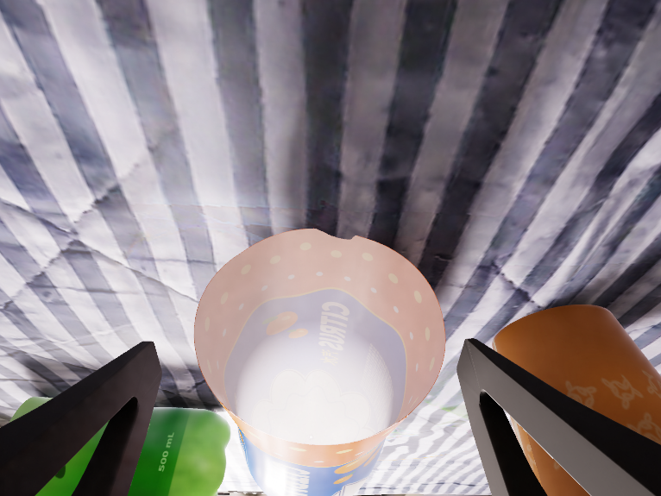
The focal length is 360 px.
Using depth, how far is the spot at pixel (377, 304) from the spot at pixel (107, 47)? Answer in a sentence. A string stretched from the spot at pixel (377, 304) to the spot at pixel (107, 47) would measure 10.6 centimeters.
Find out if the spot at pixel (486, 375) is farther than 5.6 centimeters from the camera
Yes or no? yes
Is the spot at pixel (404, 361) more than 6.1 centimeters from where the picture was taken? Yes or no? yes
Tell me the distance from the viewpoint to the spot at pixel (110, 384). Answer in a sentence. Relative to the camera, the spot at pixel (110, 384) sits at a depth of 8.0 centimeters.
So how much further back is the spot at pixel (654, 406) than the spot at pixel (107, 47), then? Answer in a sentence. Seen from the camera, the spot at pixel (654, 406) lies further off than the spot at pixel (107, 47) by about 4.3 centimeters.
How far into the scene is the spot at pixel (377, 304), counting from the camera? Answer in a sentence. The estimated depth of the spot at pixel (377, 304) from the camera is 13.1 centimeters.
